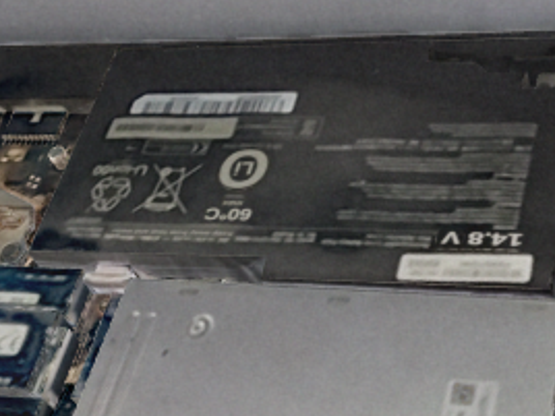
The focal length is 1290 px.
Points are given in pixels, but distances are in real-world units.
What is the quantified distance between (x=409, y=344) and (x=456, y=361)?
14mm

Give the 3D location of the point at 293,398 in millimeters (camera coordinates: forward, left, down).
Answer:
(325, -4, 48)

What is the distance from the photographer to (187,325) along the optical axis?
350mm

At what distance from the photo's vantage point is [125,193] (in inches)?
15.27

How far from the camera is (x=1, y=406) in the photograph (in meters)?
0.360

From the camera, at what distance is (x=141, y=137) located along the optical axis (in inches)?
15.77

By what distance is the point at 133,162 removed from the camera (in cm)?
39.5

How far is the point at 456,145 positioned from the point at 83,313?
117 millimetres

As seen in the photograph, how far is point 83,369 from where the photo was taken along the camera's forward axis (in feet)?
1.177

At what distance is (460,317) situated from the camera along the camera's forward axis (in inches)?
12.73

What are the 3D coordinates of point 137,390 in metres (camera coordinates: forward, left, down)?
(0.342, 0.036, 0.048)

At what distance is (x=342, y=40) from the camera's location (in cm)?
41.0

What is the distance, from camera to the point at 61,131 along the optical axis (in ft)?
1.401

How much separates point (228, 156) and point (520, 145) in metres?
0.087

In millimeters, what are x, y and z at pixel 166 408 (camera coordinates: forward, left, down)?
(335, 28, 52)
